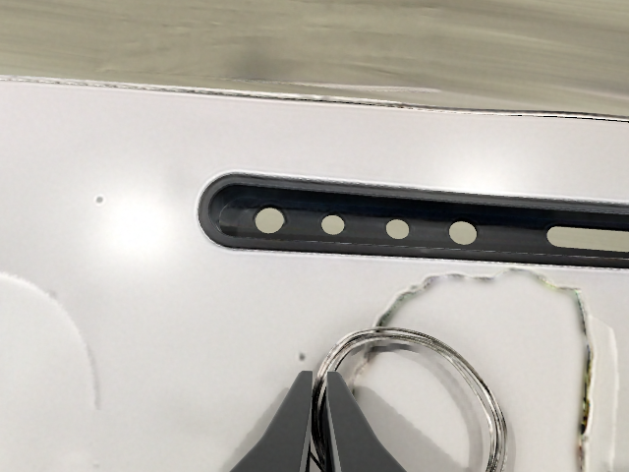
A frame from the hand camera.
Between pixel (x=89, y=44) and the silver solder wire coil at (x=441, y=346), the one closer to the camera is the silver solder wire coil at (x=441, y=346).
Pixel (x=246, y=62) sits 43 cm from the camera.
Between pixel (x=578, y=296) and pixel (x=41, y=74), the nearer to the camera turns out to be pixel (x=578, y=296).
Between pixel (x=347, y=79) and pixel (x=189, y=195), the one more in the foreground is pixel (x=189, y=195).
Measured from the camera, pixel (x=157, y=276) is 12 cm away.
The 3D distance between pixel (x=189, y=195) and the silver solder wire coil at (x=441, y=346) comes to 9 cm.
